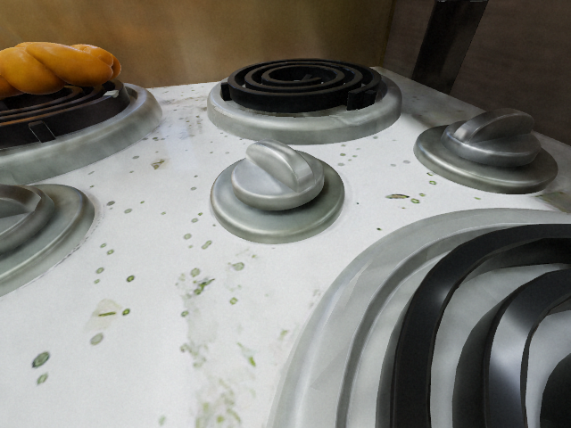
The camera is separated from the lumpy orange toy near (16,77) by 12.4 cm.
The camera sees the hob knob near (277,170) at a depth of 7.9 cm.
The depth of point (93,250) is 7.6 cm.
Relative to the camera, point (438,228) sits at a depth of 6.3 cm.
